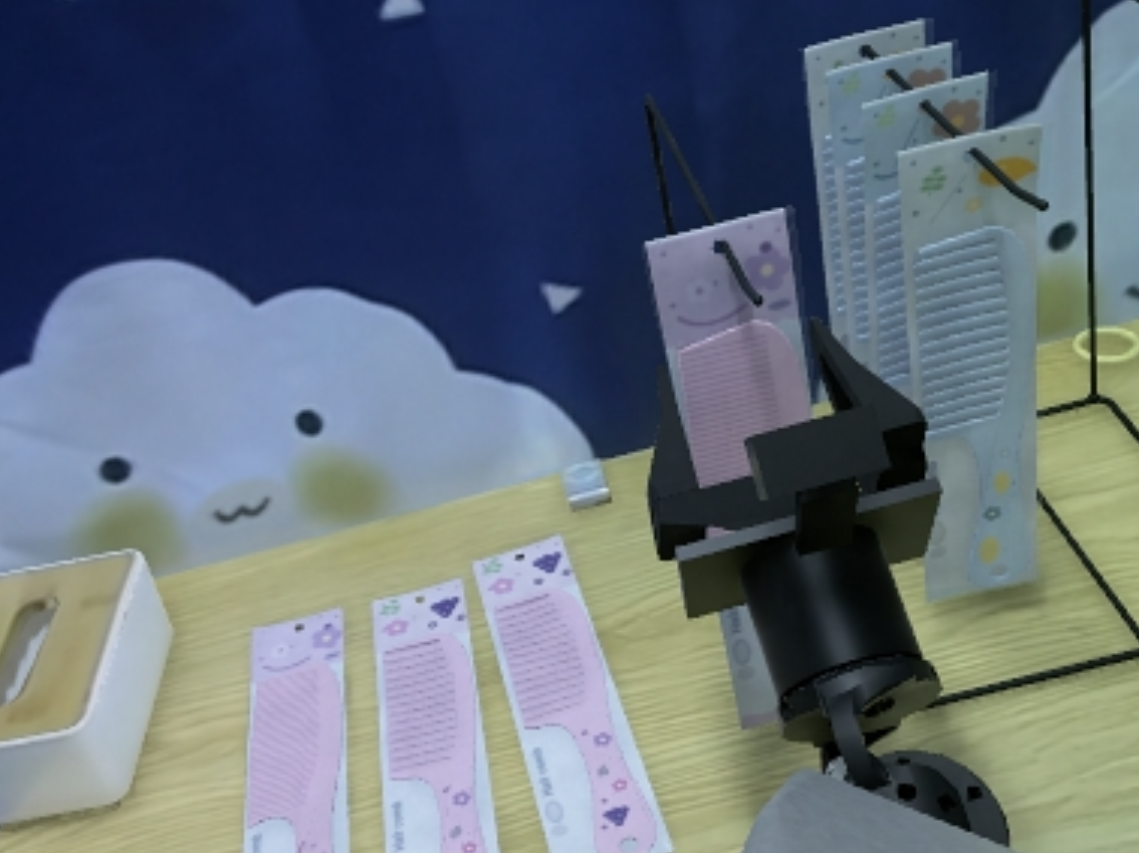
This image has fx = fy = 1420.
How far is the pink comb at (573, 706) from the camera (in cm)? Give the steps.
True size ≈ 6.2 cm
Opposite edges: (512, 725), (620, 692)
Size in the image = sqrt((620 - 512)^2 + (725 - 692)^2) = 113 px
Distance = focal length * true size / size in the image = 1420 * 6.2 / 113 = 77.9 cm
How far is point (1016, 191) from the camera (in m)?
0.55
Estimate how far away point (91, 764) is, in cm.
78.1
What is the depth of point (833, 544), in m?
0.52
